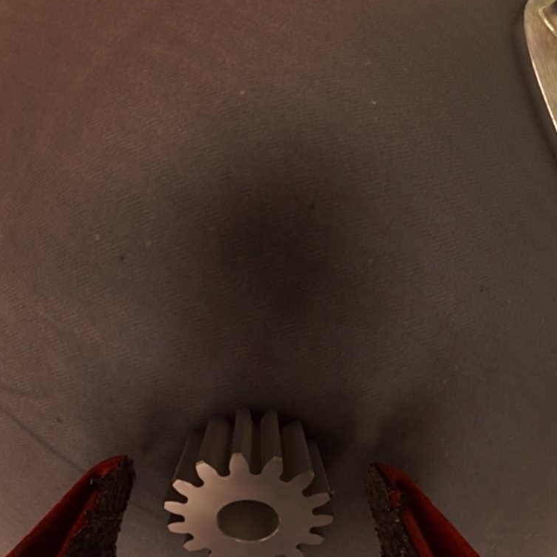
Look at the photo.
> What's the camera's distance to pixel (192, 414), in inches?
Around 3.4 in
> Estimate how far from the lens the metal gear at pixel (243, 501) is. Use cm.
Around 8.0 cm
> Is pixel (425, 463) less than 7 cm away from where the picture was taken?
No
